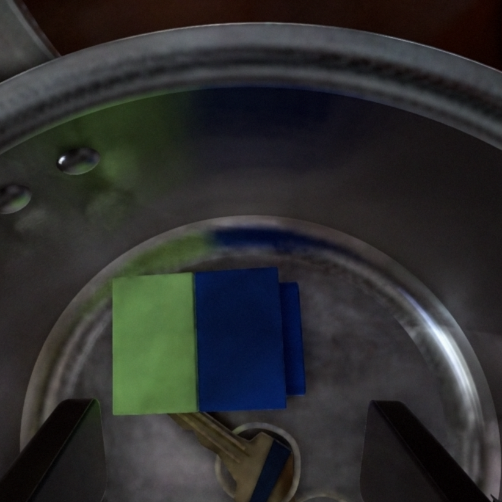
sideways + vertical offset from gripper axis to the spot at pixel (229,176)
Measure in inches. 0 in to the left; 2 in up
How far off is the key seen at (259,479) from whoever took this picture? Measure in inches. approx. 5 in
how far ahead of the gripper tips is the spot at pixel (254,243) along its axis
Measure in inches. approx. 2 in
